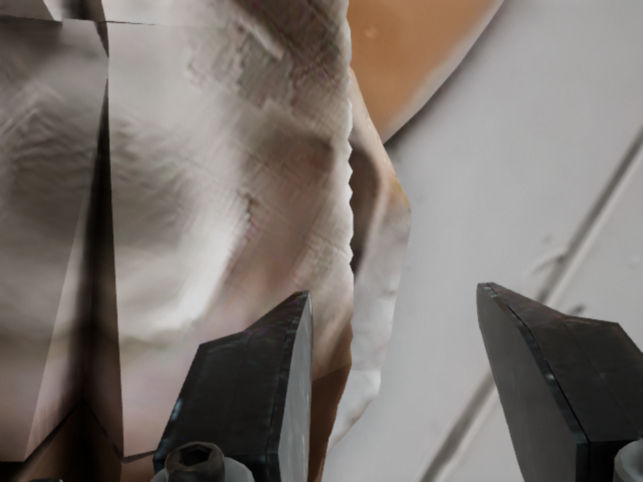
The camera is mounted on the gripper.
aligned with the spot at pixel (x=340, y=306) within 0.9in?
yes

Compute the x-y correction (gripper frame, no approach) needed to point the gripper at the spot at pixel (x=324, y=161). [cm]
left 1.3cm, up 2.2cm

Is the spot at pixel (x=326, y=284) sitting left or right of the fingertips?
left

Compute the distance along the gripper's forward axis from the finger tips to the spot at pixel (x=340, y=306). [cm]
1.7cm

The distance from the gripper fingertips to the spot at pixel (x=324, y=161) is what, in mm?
29mm

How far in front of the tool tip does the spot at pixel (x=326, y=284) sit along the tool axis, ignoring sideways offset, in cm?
1.3cm

